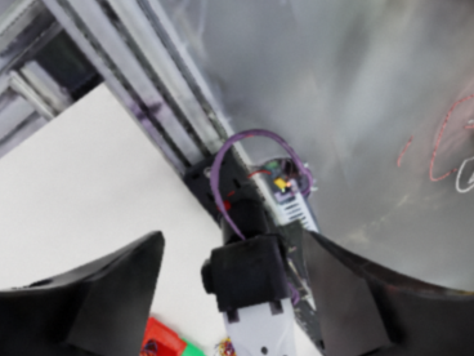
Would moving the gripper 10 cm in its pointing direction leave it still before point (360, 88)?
yep

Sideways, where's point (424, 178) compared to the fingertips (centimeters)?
27.5 cm to the right

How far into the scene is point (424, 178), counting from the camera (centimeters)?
36.6 cm

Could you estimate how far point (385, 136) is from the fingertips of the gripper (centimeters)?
28.4 cm

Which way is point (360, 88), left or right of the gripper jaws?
right

